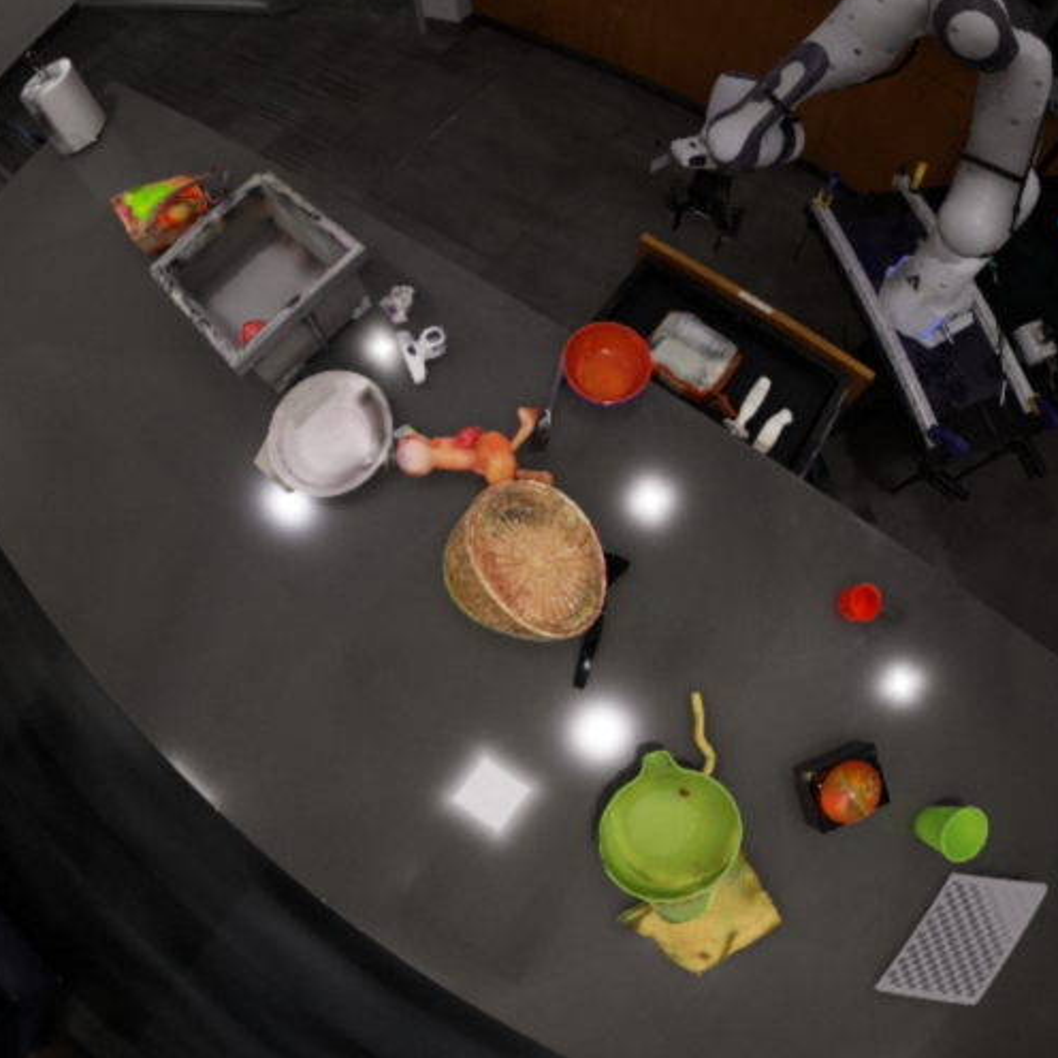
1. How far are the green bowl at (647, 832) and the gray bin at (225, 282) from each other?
My estimate is 118.8 centimeters.
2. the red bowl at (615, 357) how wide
It measures about 14.0 centimeters.
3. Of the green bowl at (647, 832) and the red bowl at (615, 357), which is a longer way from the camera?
The red bowl is deeper.
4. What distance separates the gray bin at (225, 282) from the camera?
113.0 centimeters from the camera.
